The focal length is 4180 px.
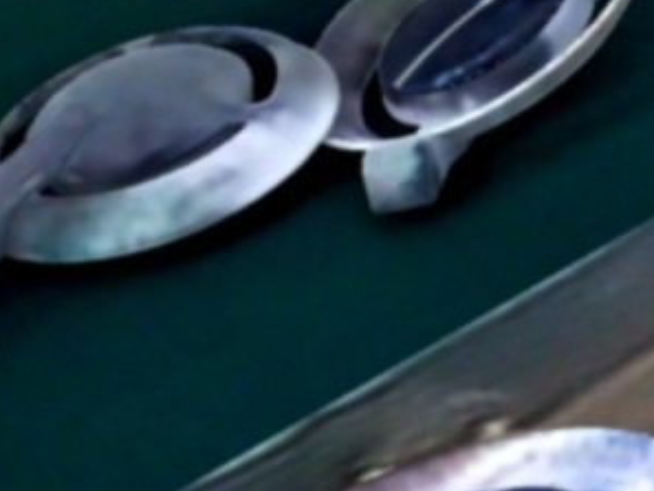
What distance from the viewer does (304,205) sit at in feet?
4.622

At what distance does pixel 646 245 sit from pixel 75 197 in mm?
199

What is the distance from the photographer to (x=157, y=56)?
143.9cm

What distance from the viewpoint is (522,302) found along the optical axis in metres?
1.313

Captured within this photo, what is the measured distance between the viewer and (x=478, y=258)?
1.360m

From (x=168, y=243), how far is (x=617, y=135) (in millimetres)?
155

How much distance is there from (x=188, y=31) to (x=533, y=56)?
0.141 m

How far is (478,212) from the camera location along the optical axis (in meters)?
1.383

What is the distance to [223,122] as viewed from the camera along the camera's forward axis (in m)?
1.409

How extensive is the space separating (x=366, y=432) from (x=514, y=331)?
6.2cm

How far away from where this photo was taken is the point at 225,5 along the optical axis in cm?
153.2

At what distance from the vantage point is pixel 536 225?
1.369 metres

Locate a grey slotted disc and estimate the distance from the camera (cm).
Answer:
[109,126], 141.2 cm

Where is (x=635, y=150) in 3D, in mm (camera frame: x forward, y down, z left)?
(1394, -32, -103)

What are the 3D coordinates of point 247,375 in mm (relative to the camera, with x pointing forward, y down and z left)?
(1333, 41, 25)
